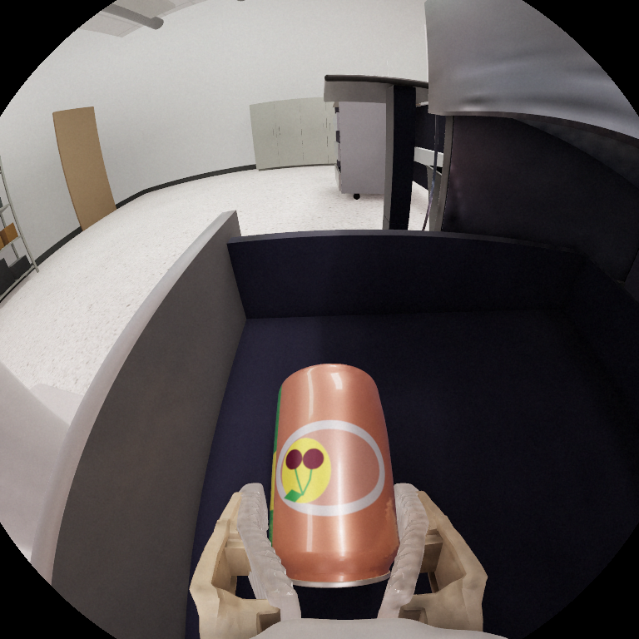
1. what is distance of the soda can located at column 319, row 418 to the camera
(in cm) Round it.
Around 12 centimetres
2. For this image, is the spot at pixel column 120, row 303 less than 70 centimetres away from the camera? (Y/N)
N
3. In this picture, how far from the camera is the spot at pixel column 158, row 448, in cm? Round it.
Around 12 centimetres
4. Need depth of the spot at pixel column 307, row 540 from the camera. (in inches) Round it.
Around 3 inches
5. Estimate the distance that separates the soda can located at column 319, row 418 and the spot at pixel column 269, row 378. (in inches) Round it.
Around 5 inches
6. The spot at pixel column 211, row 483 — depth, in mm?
Around 161 millimetres
